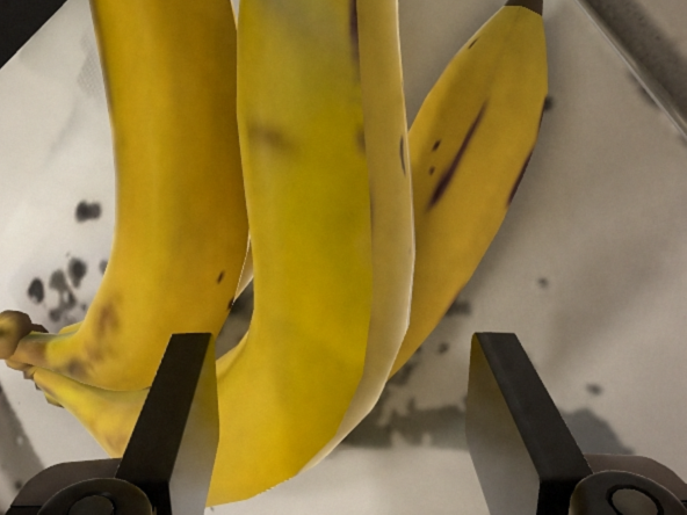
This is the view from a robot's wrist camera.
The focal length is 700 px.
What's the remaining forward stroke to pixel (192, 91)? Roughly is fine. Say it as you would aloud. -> six centimetres
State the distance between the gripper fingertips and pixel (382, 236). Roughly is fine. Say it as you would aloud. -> three centimetres
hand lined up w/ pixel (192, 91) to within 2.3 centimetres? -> no
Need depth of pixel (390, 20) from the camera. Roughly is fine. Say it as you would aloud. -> fourteen centimetres
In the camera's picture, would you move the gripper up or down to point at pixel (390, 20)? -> up
